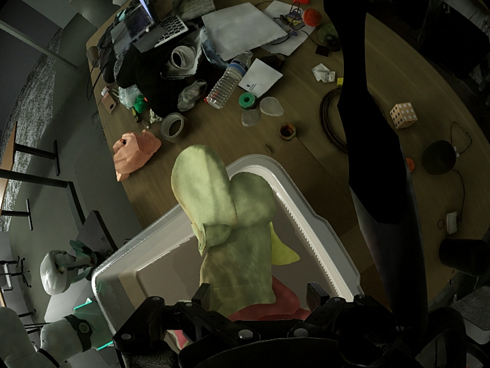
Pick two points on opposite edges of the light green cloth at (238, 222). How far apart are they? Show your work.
Real size ≈ 9.4 cm
Edges: (196, 235), (275, 212)
Apparent size = sqrt((275 - 196)^2 + (235 - 212)^2) = 82 px
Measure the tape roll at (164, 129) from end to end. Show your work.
Real size ≈ 9.3 cm
Edges: (166, 139), (183, 115)
Apparent size = sqrt((183 - 166)^2 + (139 - 115)^2) = 29 px
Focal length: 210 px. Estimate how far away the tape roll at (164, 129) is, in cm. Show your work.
Depth = focal length * real size / apparent size = 210 * 9.3 / 29 = 67.3 cm
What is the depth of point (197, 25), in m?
0.634
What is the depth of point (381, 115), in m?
0.013
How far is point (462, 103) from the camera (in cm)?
40.8
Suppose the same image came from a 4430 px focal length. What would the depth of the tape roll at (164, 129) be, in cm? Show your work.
Depth = focal length * real size / apparent size = 4430 * 9.3 / 29 = 1420.7 cm
